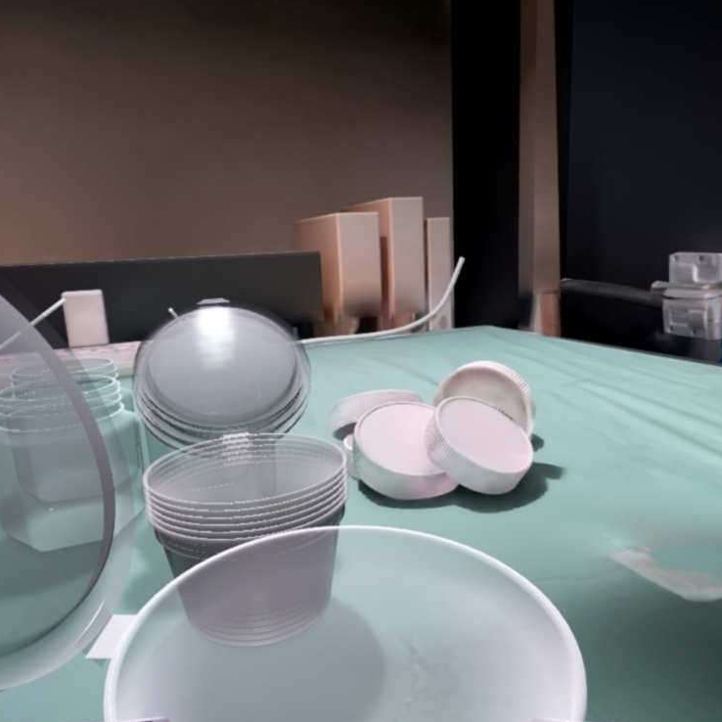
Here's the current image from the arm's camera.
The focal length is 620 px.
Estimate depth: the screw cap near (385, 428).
0.333 m.
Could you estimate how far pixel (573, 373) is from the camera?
0.582 m.
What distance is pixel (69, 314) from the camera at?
0.661 m.
